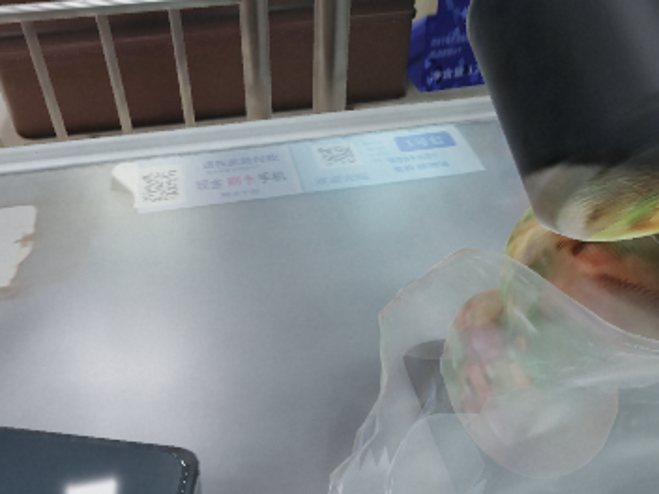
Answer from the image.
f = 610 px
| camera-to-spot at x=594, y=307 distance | 0.250 metres |
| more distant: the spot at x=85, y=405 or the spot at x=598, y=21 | the spot at x=85, y=405 |
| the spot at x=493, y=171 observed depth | 0.573 metres |
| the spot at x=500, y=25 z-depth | 0.176 metres |
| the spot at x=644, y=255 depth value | 0.242 metres |
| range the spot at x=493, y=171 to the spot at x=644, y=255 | 0.341 metres |
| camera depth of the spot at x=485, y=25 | 0.183 metres |
